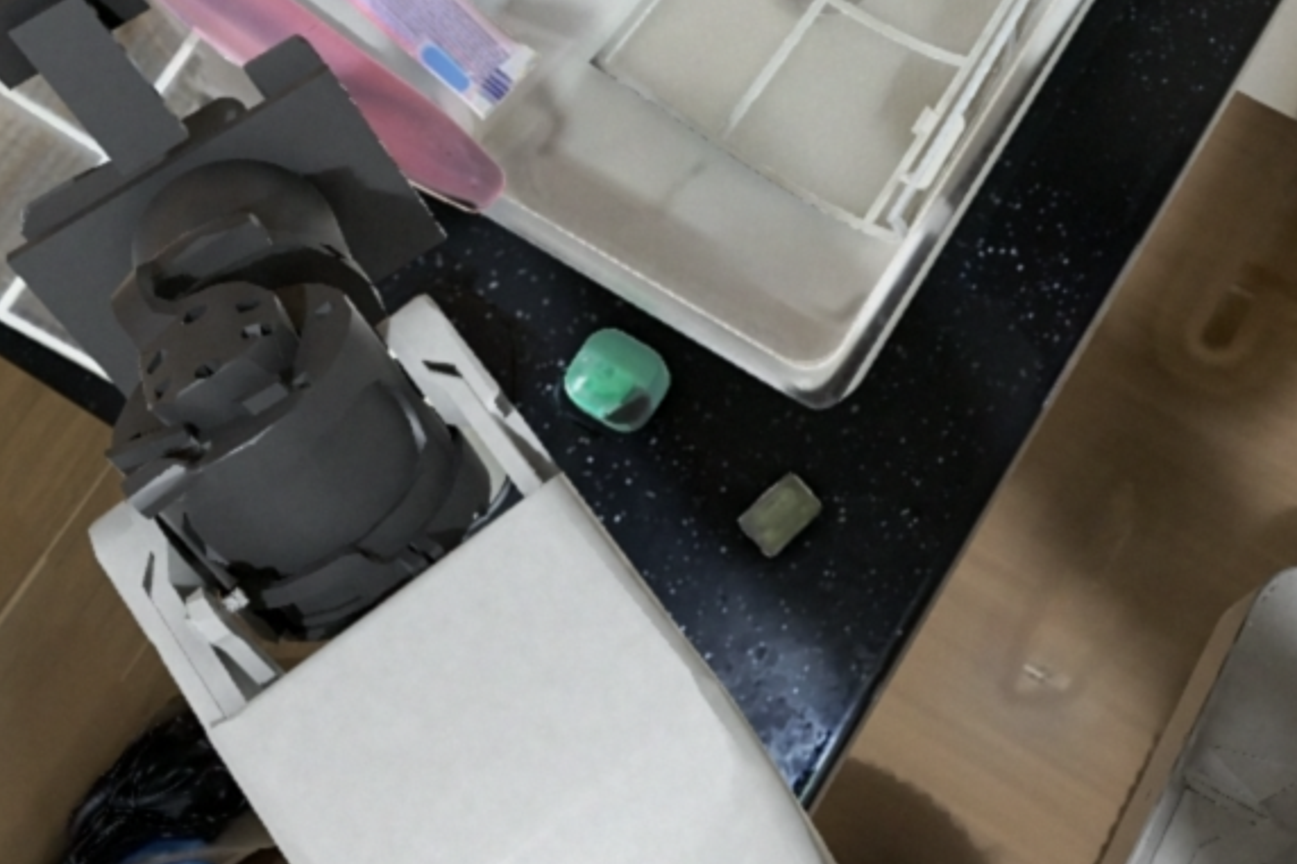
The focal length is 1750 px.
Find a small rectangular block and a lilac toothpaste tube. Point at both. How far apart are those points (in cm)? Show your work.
Small rectangular block: pixel (783, 524), depth ≈ 79.9 cm
Lilac toothpaste tube: pixel (459, 41), depth ≈ 73.8 cm
Offset across the image ≈ 25.2 cm
Depth offset = 79.9 − 73.8 = 6.1 cm
Distance = √(offset across the image² + depth offset²) = √(25.2² + 6.1²) = 25.9 cm
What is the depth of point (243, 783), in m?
0.36
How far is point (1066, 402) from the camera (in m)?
1.64
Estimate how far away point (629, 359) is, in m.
0.81
